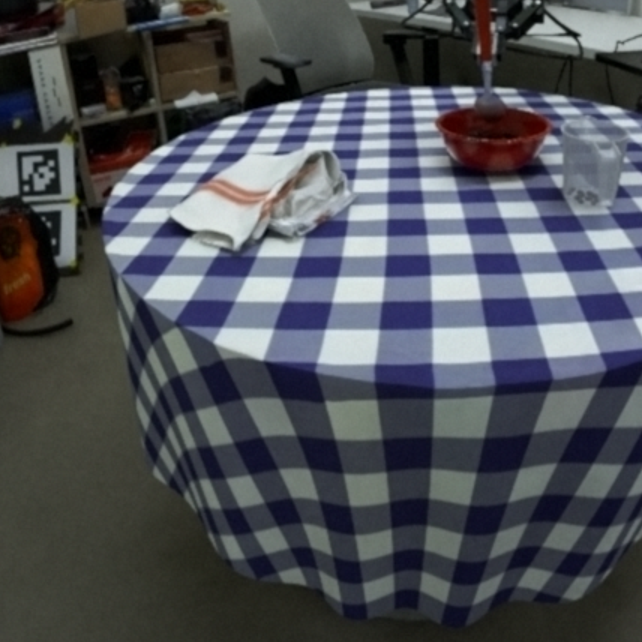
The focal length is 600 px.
Q: Give the depth of the orange bag at 21,251 relative to the camera.
A: around 167.7 cm
Q: What is the distance between the camera and the clear jug at 593,156?
A: around 59.2 cm
Q: From where the camera stands, is the white towel at 264,189 or the spot at pixel 51,461 closer?
A: the white towel at 264,189
